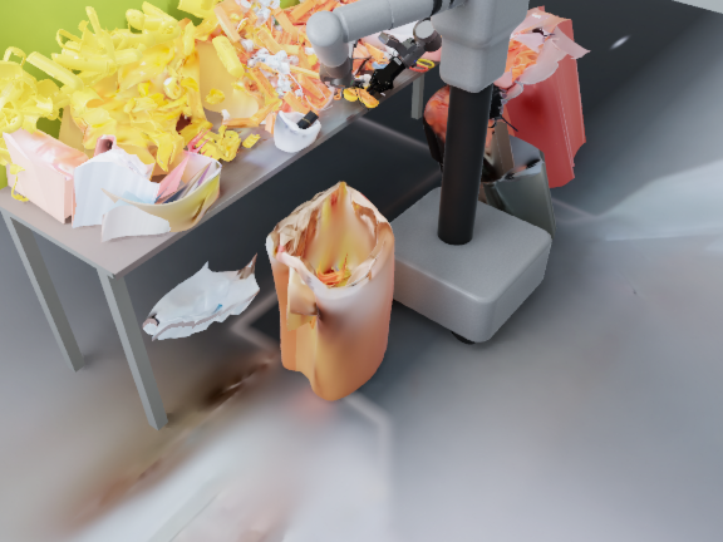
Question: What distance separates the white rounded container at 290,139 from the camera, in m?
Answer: 2.0 metres.

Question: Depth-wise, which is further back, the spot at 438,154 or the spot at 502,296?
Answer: The farther one is the spot at 438,154.

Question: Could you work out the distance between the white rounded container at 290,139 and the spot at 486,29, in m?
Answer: 0.6 metres

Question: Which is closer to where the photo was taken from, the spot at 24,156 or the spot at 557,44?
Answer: Should be the spot at 24,156.

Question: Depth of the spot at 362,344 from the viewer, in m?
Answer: About 2.2 metres.

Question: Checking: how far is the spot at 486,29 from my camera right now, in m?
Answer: I'd estimate 1.9 metres.

